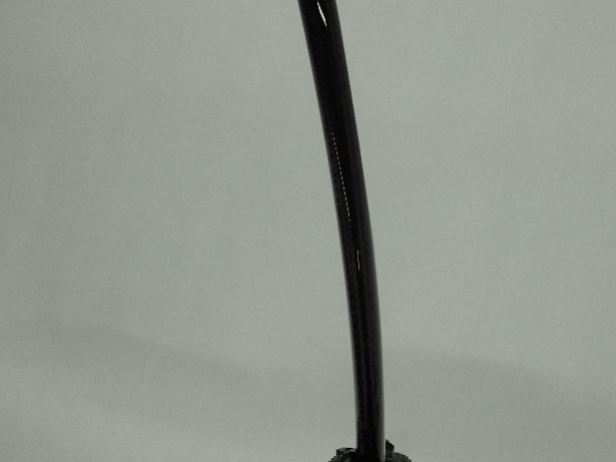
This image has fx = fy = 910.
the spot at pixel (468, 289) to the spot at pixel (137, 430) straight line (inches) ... 3.6
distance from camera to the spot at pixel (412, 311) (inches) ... 8.4
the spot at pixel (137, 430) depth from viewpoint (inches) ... 9.2
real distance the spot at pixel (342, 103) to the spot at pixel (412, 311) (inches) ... 5.7
